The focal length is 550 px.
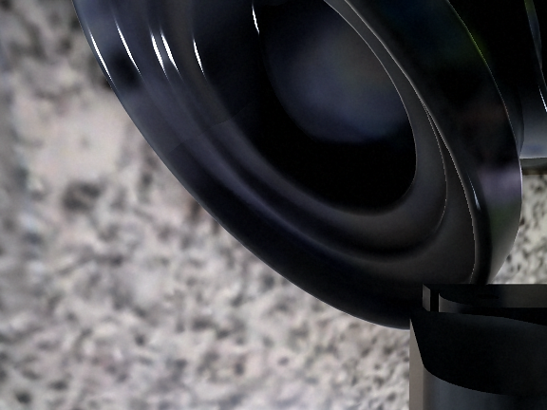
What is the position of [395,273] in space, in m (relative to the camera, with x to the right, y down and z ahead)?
(0.026, 0.015, 0.118)

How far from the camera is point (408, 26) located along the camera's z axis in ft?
0.202

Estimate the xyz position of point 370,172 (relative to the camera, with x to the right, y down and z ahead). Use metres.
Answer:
(0.023, -0.008, 0.131)

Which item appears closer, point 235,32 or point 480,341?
point 480,341

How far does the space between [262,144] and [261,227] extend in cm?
2.4

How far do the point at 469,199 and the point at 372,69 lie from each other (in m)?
0.042

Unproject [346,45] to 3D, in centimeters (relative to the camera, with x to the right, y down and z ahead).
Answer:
(1.4, -3.1, 10.6)

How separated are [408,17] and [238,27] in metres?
0.075

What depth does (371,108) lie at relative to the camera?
0.111 m

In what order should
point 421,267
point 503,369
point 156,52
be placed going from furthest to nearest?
point 156,52
point 421,267
point 503,369

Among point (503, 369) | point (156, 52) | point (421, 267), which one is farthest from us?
point (156, 52)

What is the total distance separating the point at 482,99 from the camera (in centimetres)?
6.7

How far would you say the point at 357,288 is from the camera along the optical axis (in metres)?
0.132

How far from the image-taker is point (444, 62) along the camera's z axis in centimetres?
6.4

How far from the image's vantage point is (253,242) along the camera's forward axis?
0.150 meters

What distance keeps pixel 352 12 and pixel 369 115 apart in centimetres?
3.3

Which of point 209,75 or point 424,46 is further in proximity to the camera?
point 209,75

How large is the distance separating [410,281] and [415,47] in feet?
0.212

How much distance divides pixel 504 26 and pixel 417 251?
0.045 meters

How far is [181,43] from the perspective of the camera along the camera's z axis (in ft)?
0.413

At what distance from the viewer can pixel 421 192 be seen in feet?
0.330

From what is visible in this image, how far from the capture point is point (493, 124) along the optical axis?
0.068 meters

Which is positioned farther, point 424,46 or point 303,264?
point 303,264
